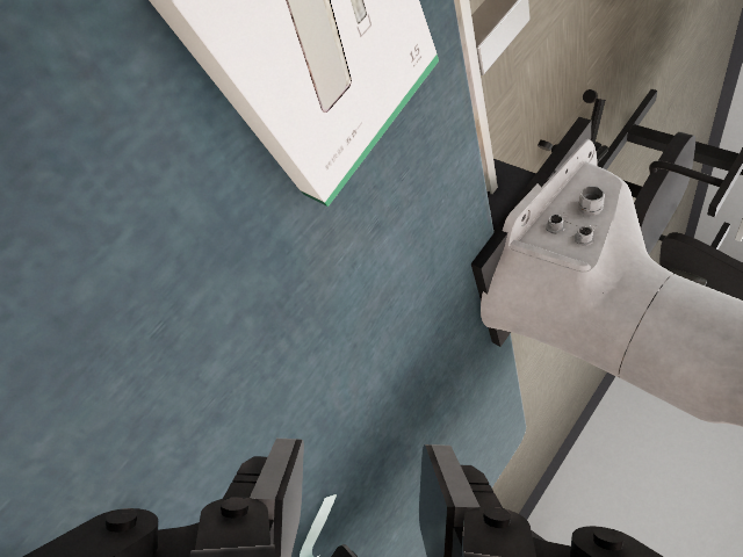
Expressed in the hand's own frame, the displacement to the spot at pixel [304, 140] is 3 centimetres to the left, 11 centimetres up and 15 centimetres forward.
Per the wrist feed, pointing the jaws at the spot at pixel [334, 140] needs a move up.
Measured left/right from the fingertips, the spot at pixel [285, 154] sits 4 centimetres to the left.
The fingertips would draw level with the spot at pixel [334, 140] after a forward move of 17 centimetres.
